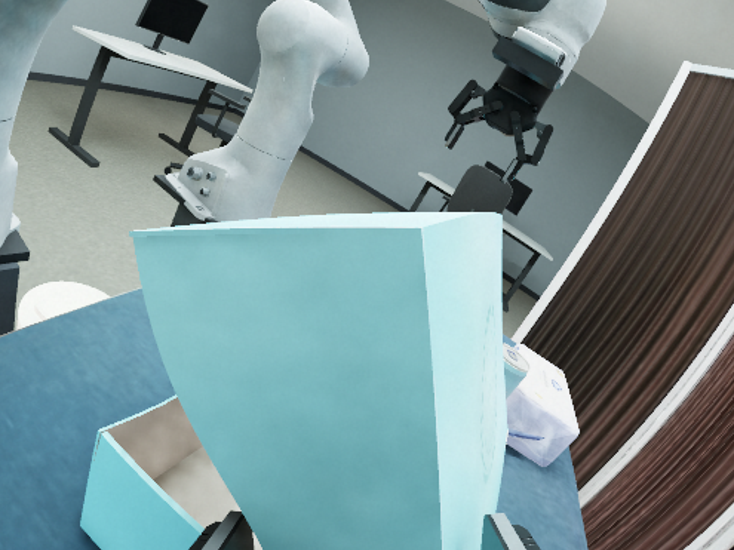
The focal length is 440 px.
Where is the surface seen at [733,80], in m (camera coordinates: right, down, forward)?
(1.053, -0.567, 0.863)

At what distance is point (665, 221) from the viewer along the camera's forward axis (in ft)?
3.29

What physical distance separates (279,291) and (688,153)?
1.32 m

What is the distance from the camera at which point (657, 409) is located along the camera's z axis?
0.83 meters

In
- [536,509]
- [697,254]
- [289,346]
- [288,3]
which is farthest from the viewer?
[697,254]

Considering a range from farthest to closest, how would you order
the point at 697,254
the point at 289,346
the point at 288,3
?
the point at 697,254
the point at 288,3
the point at 289,346

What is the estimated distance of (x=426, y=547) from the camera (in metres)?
0.11

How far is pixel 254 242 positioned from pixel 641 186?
1.34 meters

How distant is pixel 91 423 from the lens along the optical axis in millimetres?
272

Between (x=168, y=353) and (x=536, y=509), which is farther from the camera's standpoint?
(x=536, y=509)

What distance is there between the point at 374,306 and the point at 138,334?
36.6 cm

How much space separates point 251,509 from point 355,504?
0.122 feet

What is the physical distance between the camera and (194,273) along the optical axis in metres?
0.12

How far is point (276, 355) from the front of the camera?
112 millimetres

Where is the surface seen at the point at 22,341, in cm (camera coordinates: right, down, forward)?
(-29.1, 5.6, 28.8)

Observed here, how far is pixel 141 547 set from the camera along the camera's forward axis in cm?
17.9

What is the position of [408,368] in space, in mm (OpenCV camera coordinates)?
(10, 22, 101)

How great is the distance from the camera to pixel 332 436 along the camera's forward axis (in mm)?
110

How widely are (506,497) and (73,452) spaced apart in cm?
44.6

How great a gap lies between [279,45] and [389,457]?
59.8 cm

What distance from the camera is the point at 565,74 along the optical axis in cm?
51.1

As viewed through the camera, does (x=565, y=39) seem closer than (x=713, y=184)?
Yes

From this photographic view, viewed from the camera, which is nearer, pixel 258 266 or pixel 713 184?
pixel 258 266
